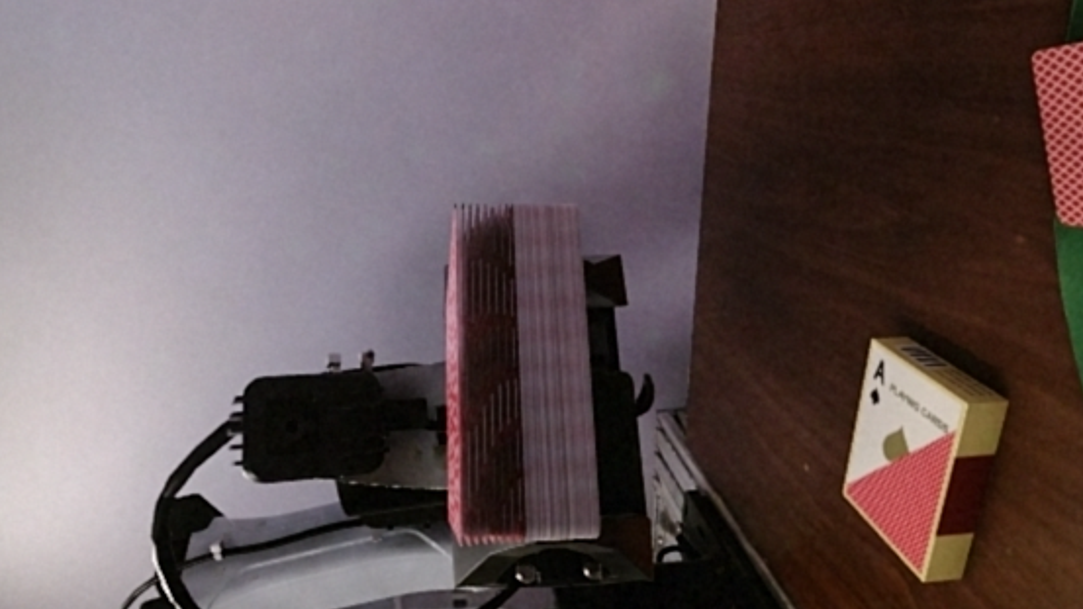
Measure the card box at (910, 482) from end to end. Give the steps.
Actual size ≈ 9.4 cm
Edge pixels: (893, 549), (943, 360)
Size in pixels = √((943 − 893)² + (549 − 360)²) = 196 px
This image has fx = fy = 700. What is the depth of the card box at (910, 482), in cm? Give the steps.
Distance from the camera = focal length × actual size / size in pixels = 700 × 9.4 / 196 = 33.6 cm
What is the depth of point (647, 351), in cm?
72.3
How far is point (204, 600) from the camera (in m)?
0.391
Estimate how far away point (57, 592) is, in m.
0.715
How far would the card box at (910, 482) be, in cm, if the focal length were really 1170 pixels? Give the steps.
Distance from the camera = focal length × actual size / size in pixels = 1170 × 9.4 / 196 = 56.1 cm
